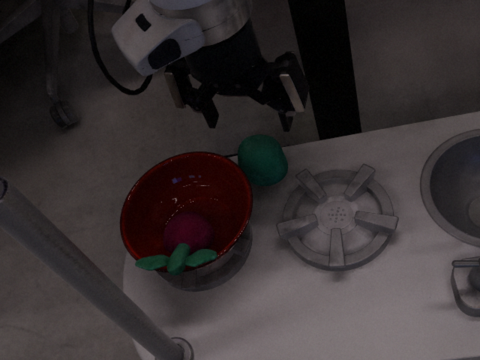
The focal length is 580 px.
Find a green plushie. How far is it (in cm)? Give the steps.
Location: (263, 171)
Edge pixels: (247, 137), (277, 182)
Size in pixels = √((277 − 247)² + (182 − 137)²) = 54 px
Physical size ≈ 6.9 cm
Distance from the camera = focal length × physical size / size in pixels = 580 × 6.9 / 54 = 74.1 cm
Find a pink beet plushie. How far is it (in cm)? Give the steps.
Location: (181, 241)
Edge pixels: (135, 262), (213, 229)
Size in pixels = √((213 − 135)² + (262 − 229)²) = 85 px
Physical size ≈ 9.4 cm
Distance from the camera = focal length × physical size / size in pixels = 580 × 9.4 / 85 = 64.1 cm
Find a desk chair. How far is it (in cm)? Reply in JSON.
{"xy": [66, 114], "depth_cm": 149.5}
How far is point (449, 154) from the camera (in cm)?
71.6
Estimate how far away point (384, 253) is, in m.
0.654
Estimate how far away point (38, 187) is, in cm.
144.6
